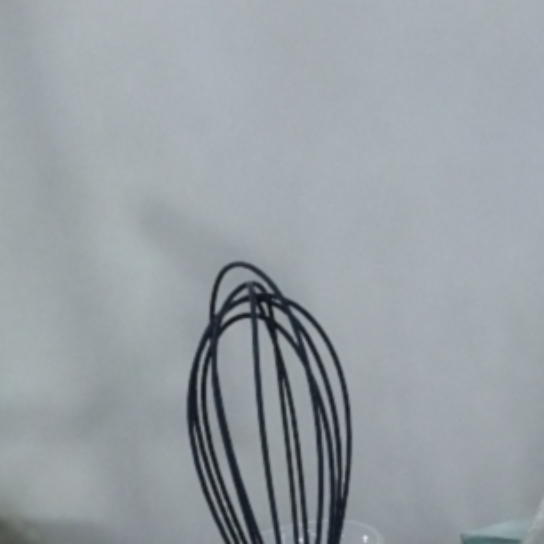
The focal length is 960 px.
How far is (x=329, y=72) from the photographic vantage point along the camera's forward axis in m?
0.689

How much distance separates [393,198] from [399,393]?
14.3 cm

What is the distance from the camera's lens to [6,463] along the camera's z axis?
2.888 ft

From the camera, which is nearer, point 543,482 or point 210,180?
point 543,482

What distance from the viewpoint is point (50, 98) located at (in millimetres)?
794

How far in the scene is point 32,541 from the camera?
34.76 inches

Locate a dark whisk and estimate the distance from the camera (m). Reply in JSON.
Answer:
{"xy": [214, 340], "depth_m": 0.302}

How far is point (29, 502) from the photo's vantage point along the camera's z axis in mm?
877

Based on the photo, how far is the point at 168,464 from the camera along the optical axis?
80.4cm

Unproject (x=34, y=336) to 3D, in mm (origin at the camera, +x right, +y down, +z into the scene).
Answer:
(-200, 57, 841)

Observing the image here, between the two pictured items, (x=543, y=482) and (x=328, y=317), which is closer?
(x=543, y=482)

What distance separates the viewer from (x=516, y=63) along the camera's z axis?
0.631 metres

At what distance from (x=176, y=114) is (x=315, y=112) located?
113mm

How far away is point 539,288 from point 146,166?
31.5cm

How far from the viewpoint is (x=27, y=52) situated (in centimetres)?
79.6

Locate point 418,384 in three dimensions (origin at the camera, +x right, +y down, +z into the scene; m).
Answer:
(0.107, 0.082, 0.695)

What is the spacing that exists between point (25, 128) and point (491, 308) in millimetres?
401
